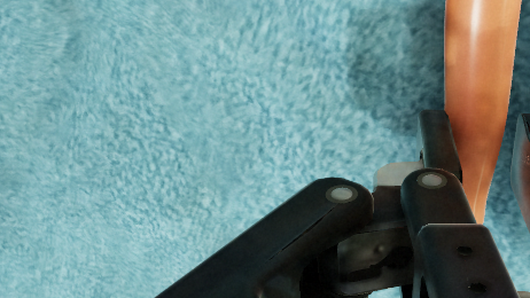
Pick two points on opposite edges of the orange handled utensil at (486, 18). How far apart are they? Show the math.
Real size ≈ 1.7 cm
Edges: (445, 16), (518, 20)
Apparent size = √((518 - 445)² + (20 - 16)²) = 73 px
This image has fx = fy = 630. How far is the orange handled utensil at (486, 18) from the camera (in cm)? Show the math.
Distance = focal length · real size / apparent size = 630 · 1.7 / 73 = 14.7 cm
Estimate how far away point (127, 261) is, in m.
0.210
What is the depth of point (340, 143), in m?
0.184
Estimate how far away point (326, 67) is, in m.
0.175
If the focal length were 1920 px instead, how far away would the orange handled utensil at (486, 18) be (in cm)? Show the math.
Distance = focal length · real size / apparent size = 1920 · 1.7 / 73 = 44.7 cm
